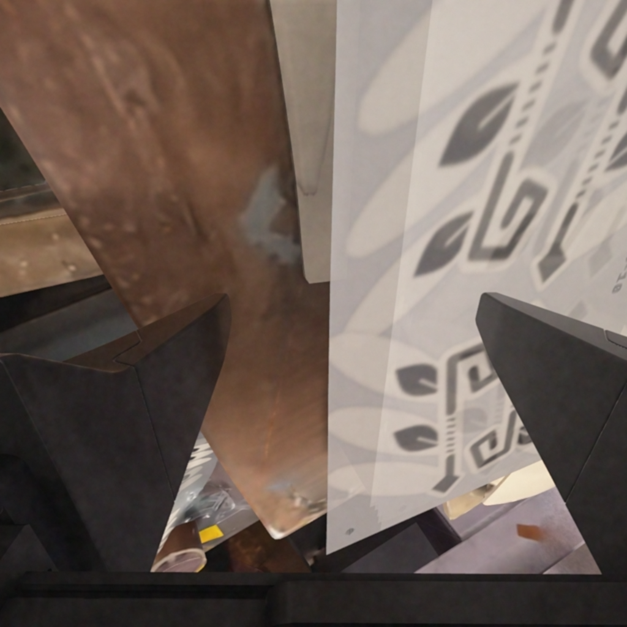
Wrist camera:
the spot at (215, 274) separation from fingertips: 4.9 cm
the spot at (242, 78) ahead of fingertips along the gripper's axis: 2.0 cm
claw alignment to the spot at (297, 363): Left 1.9 cm, down 4.1 cm
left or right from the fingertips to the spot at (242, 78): Left
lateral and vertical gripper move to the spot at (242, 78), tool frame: Left 3.2 cm, up 6.2 cm
